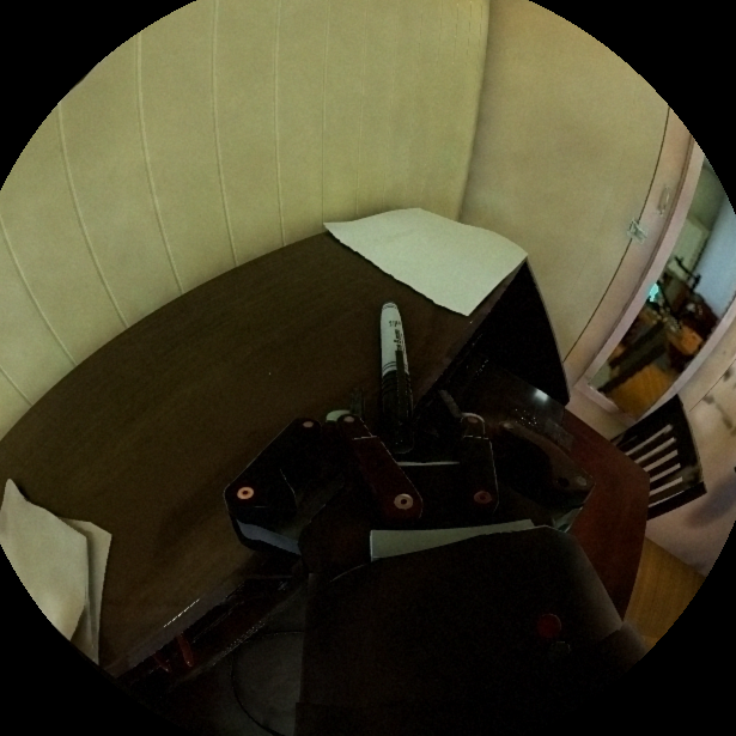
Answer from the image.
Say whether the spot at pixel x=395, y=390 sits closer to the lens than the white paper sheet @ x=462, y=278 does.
Yes
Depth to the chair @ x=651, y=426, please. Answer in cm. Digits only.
55.3
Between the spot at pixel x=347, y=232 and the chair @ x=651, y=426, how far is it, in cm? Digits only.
104.9
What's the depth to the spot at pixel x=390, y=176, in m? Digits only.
0.468
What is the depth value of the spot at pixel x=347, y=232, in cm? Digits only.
37.8
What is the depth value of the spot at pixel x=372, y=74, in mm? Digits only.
272
